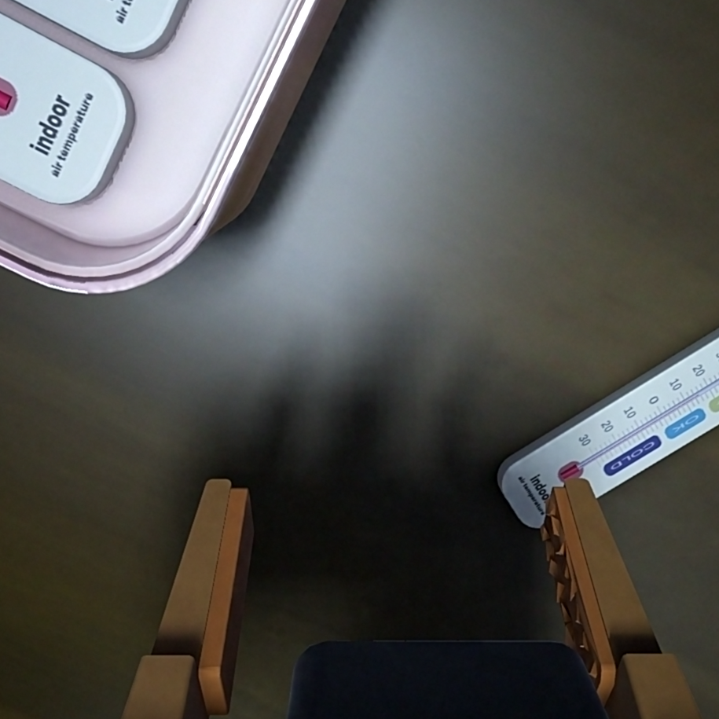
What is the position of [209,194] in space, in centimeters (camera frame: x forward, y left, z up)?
(15.2, 3.0, 3.2)

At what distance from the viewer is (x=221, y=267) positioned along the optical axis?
11.22 inches

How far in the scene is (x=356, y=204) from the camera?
0.924 ft

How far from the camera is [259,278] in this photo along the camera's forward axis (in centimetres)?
28.6

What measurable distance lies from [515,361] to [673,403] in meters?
0.06

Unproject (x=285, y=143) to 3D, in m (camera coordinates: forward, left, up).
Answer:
(0.276, 0.026, 0.078)

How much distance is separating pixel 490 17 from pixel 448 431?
0.499 feet

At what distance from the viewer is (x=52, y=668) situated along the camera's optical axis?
0.32m

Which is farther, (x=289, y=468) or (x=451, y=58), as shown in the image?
(x=289, y=468)

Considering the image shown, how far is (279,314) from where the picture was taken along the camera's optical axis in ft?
0.95

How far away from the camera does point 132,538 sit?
30.7 centimetres

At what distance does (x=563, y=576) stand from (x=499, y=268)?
0.18 m

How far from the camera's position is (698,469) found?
31.0 cm

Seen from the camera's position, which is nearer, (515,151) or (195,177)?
(195,177)

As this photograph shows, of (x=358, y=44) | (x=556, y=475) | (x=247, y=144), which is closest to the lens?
(x=247, y=144)

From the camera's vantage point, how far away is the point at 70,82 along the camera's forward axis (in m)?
0.16

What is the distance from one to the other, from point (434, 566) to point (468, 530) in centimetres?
2.1
